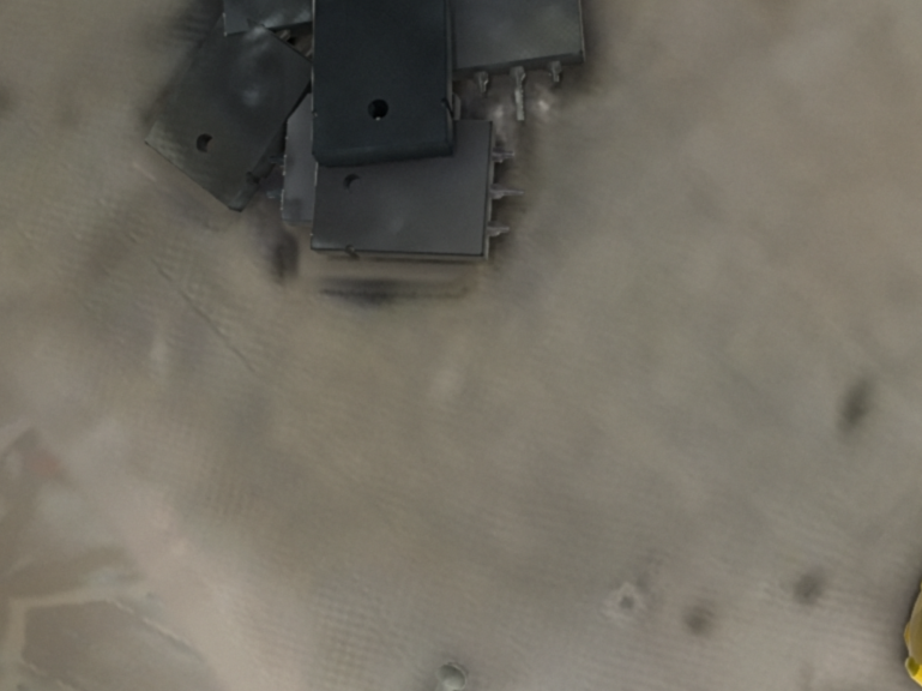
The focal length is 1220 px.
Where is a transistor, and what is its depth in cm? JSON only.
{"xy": [435, 211], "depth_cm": 17.8}
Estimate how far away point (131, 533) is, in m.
0.195
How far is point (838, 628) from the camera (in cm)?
17.0
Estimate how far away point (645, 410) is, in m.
0.178
